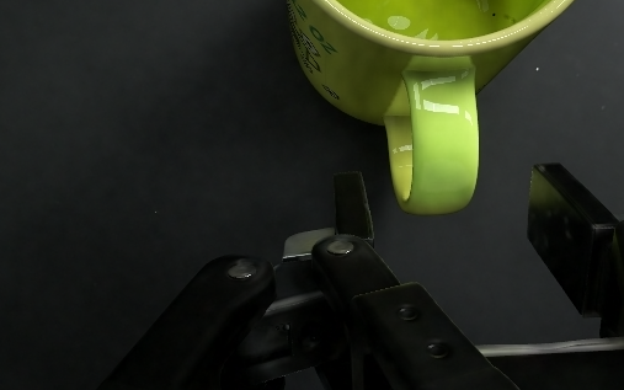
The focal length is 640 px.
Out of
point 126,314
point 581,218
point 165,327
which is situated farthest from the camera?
point 126,314

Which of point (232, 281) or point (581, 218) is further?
point (581, 218)

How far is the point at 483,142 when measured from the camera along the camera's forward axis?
24.6 centimetres

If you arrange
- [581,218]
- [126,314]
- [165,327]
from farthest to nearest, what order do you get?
[126,314] > [581,218] > [165,327]

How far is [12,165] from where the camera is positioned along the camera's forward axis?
0.813 feet

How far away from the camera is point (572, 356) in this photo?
92mm

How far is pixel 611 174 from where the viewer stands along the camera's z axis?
0.244 meters

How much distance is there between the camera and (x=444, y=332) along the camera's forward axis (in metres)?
0.088

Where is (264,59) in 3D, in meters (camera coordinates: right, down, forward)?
(-0.019, -0.053, 0.250)

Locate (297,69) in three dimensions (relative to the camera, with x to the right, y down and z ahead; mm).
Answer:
(-6, -49, 250)

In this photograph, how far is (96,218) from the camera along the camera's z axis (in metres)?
0.245

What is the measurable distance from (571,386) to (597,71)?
0.193m

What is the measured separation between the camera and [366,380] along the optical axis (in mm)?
98

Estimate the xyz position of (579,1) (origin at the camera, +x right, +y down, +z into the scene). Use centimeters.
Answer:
(10.6, -7.7, 25.0)

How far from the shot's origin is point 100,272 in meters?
0.243

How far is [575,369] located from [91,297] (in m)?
0.194

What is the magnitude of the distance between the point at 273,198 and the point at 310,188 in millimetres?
15

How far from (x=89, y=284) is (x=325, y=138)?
104 millimetres

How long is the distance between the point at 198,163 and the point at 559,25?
0.496ft

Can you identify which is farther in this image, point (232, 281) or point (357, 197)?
point (357, 197)

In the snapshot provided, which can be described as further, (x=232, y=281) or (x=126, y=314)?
(x=126, y=314)

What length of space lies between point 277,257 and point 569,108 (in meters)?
0.126

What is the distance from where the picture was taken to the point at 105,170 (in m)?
0.247
